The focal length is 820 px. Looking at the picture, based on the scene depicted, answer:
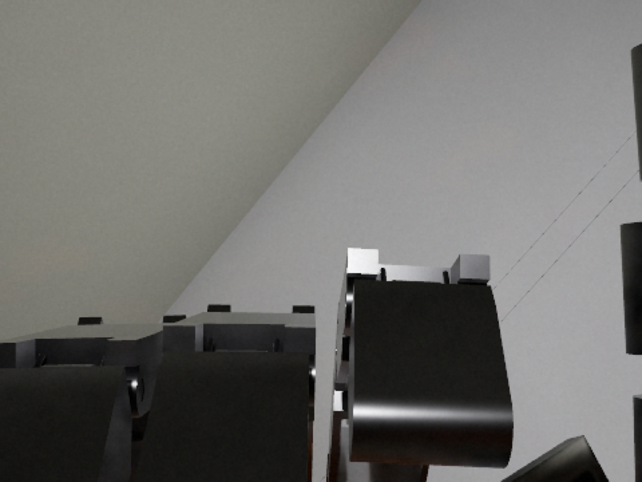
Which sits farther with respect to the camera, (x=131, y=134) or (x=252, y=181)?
(x=252, y=181)

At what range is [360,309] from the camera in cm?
16.3

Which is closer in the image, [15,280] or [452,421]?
[452,421]

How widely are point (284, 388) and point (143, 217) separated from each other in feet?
3.415

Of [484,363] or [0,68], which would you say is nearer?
[484,363]

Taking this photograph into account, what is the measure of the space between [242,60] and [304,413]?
39.22 inches

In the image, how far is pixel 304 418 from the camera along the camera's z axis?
0.148 m

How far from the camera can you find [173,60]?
106.5cm

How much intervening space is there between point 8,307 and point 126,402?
1064mm

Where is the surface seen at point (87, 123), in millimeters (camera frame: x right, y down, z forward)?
(-300, -150, 1063)

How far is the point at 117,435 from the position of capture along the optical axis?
0.158 metres

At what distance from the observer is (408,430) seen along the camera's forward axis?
14.6 centimetres

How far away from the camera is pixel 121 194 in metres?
1.132

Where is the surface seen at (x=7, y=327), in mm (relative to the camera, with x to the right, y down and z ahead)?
(-442, 122, 1168)

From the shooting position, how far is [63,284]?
1168mm

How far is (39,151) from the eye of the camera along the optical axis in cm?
105.7

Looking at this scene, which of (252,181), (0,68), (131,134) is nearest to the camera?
(0,68)

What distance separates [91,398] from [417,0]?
1.081 m

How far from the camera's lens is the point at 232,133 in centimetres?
115.0

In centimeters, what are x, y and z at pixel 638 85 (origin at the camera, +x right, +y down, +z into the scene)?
(6.8, -3.3, 17.5)

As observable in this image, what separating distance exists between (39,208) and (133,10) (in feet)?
0.955

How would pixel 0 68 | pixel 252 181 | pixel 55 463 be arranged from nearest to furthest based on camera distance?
pixel 55 463 < pixel 0 68 < pixel 252 181

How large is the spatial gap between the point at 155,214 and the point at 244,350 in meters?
1.015
